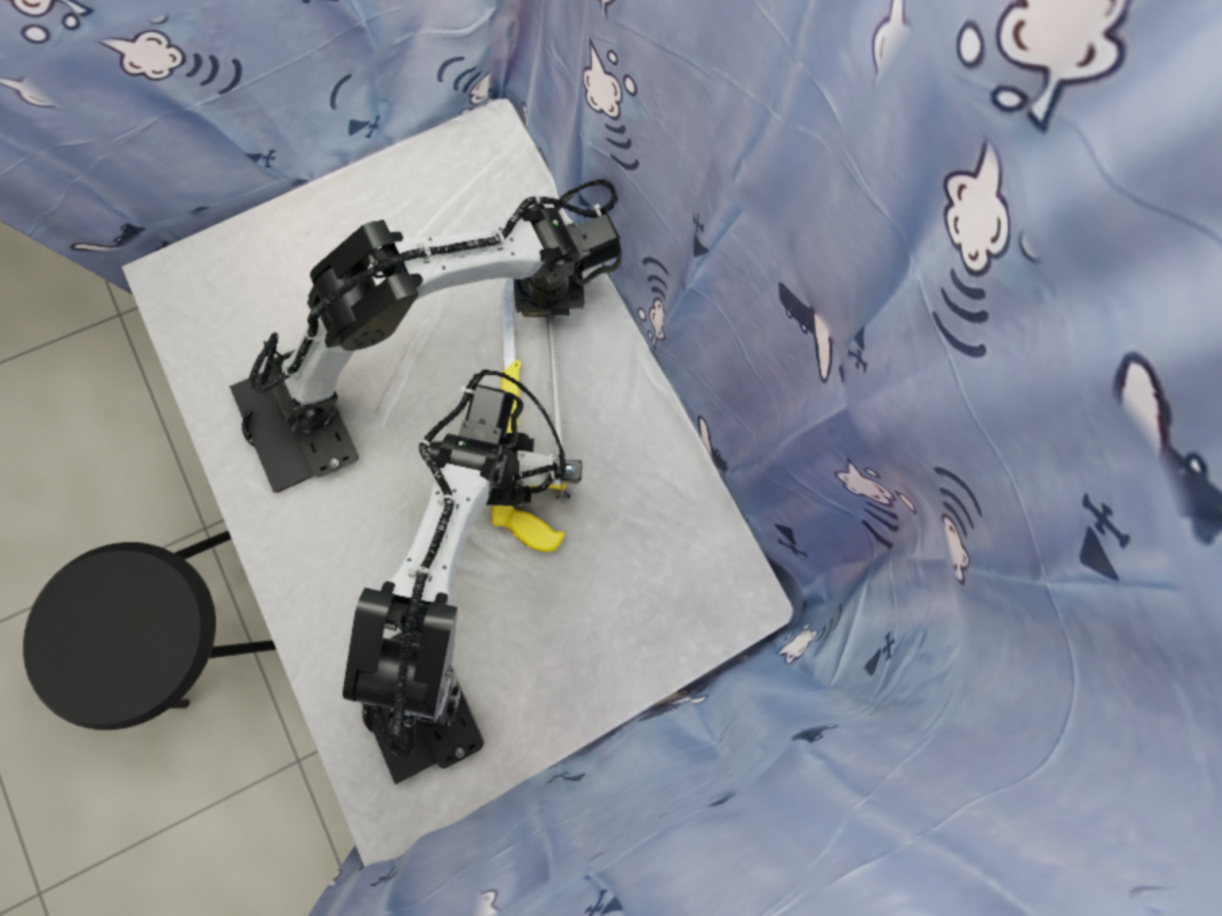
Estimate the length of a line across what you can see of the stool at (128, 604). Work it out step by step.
Actual span: about 32.1 cm
Endpoints: (104, 545), (170, 708)
Span in the image = sqrt((170 - 104)^2 + (708 - 545)^2) = 176 px
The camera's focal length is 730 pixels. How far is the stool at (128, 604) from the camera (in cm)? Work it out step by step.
Distance from the camera = focal length * actual span / span in the image = 730 * 32.1 / 176 = 133.1 cm
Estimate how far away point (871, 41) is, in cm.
50.7
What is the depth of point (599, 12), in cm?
82.2
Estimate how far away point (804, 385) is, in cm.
86.4
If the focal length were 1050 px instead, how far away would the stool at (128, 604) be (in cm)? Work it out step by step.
Distance from the camera = focal length * actual span / span in the image = 1050 * 32.1 / 176 = 191.5 cm
